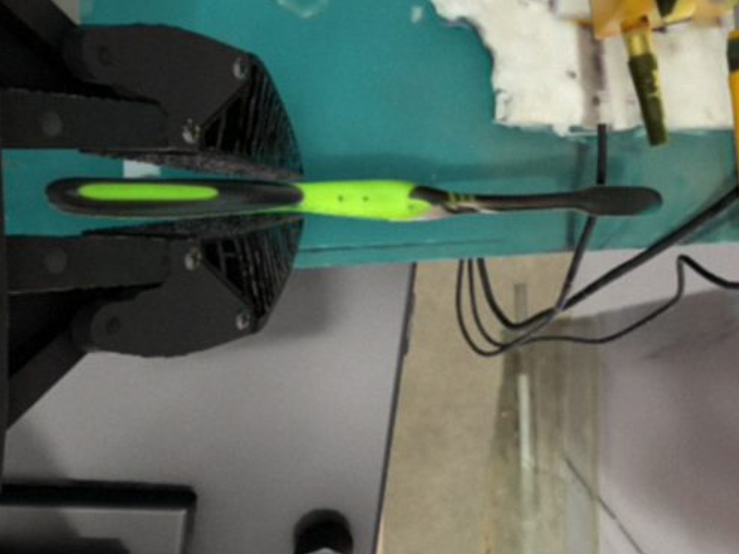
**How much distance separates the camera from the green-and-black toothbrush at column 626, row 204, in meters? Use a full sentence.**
The distance from the camera to the green-and-black toothbrush at column 626, row 204 is 0.19 meters.

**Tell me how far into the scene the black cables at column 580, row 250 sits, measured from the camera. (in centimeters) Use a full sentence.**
From the viewpoint of this photo, the black cables at column 580, row 250 is 22 centimeters away.

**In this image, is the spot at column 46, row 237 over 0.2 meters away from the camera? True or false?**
False.

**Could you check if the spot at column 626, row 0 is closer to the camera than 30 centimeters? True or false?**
True.

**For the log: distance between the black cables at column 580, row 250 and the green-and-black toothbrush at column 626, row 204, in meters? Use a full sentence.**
The Euclidean distance from the black cables at column 580, row 250 to the green-and-black toothbrush at column 626, row 204 measures 0.03 meters.

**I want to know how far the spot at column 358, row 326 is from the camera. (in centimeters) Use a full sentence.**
The spot at column 358, row 326 appears at a camera distance of 59 centimeters.

